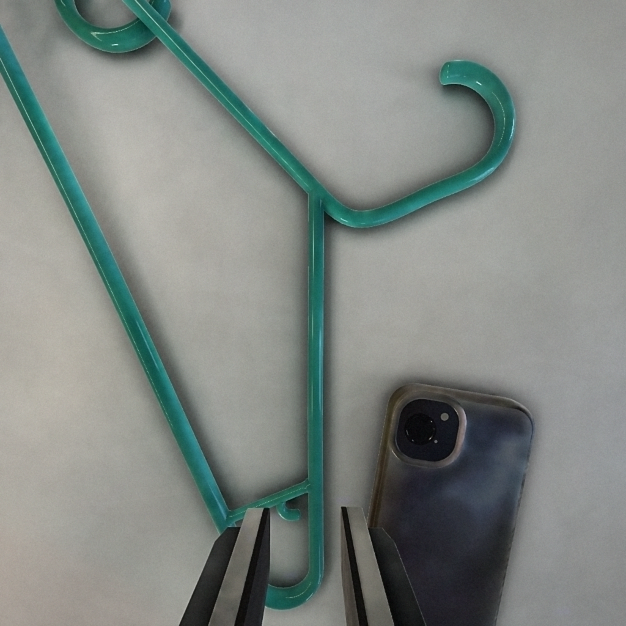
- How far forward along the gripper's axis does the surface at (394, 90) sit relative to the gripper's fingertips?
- approximately 2.8 in
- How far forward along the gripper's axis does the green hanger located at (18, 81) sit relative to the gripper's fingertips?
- approximately 2.2 in
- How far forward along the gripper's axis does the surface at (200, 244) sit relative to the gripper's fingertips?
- approximately 2.9 in
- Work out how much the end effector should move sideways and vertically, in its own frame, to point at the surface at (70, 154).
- 5.2 in to the left; 6.0 in up
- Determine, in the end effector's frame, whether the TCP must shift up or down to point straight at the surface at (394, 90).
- up
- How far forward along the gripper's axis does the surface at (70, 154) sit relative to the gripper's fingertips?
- approximately 2.9 in
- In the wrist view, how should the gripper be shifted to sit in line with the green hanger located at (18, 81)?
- 5.5 in to the left; 6.9 in up
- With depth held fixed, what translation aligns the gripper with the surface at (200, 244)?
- 2.4 in to the left; 4.0 in up
